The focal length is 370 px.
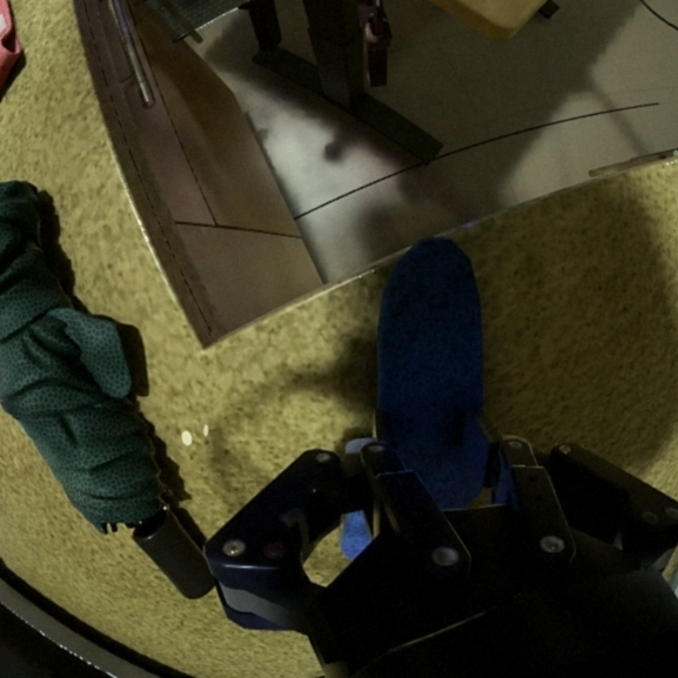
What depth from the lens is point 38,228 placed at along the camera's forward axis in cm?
16.5

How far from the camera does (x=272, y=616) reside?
70mm

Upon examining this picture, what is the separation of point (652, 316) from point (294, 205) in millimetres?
947

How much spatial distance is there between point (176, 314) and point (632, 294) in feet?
0.824

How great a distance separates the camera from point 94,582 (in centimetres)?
25.4

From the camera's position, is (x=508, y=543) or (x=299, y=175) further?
(x=299, y=175)

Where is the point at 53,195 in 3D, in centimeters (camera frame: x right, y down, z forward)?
(-17.6, -9.1, 17.3)

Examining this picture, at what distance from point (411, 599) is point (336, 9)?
2.218 feet

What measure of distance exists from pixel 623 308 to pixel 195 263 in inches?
11.85

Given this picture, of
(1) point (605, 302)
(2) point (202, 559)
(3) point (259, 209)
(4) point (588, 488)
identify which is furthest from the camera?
(3) point (259, 209)

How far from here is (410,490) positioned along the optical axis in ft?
0.297

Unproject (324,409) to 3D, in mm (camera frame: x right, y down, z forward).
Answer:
(-8, 37, 192)

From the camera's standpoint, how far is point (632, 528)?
2.72 inches

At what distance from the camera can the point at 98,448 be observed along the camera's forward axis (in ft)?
0.535

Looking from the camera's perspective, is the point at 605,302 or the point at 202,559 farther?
the point at 202,559

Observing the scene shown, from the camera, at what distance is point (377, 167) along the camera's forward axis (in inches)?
37.35

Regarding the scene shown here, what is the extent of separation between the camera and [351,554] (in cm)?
19.7

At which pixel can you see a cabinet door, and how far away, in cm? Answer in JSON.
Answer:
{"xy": [215, 168], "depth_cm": 42.7}
